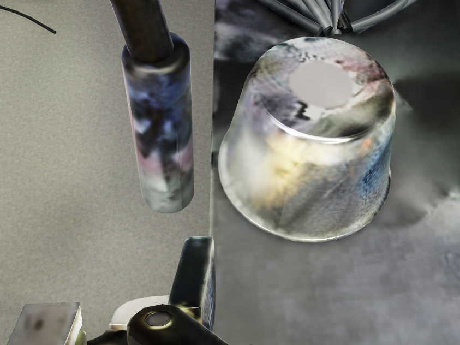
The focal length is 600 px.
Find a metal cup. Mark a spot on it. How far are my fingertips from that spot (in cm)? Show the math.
Where the fingertips would meet: pixel (368, 249), depth ≈ 17.0 cm
Metal cup: pixel (320, 153), depth ≈ 21.9 cm
Ahead = object depth - fingertip depth = 21.9 - 17.0 = 4.9 cm
Right of the fingertips ≈ -0.7 cm
Down from the fingertips ≈ -2.5 cm
Total distance = sqrt(ahead^2 + right^2 + down^2) = sqrt(4.9^2 + (-0.7)^2 + (-2.5)^2) = 5.5 cm
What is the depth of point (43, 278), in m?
1.107
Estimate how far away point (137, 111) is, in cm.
26.7
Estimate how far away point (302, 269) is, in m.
0.245
